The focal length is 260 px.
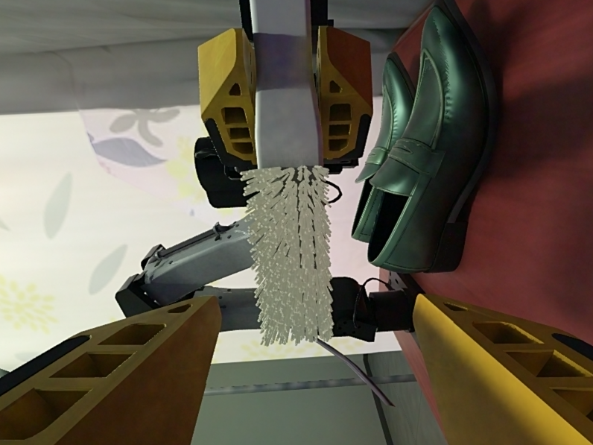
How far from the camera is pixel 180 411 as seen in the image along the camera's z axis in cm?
7.1

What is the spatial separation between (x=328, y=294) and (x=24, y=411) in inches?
3.77

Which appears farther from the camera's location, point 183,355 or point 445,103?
point 445,103

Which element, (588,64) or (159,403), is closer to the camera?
(159,403)

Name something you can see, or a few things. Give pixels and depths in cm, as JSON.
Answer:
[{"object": "white shoe brush", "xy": [301, 288], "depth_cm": 12.0}, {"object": "green leather loafer", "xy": [420, 218], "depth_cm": 26.8}]

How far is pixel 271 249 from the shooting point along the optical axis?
0.114 meters

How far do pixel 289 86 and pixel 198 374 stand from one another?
0.113 metres

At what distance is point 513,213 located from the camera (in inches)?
8.28

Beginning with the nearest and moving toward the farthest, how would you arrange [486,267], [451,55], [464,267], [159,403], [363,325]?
[159,403], [451,55], [486,267], [464,267], [363,325]

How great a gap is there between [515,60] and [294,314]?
0.878 ft

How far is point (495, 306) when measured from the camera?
23.6cm

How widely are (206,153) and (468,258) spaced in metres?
0.297

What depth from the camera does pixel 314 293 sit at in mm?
124

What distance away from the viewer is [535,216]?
18.9 cm

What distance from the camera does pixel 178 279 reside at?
33.1cm

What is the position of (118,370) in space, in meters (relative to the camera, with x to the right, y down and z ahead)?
(-0.036, 0.031, 0.054)

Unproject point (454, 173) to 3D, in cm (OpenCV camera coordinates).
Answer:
(15.7, -4.7, 24.3)

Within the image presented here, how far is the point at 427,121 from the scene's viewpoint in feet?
0.832
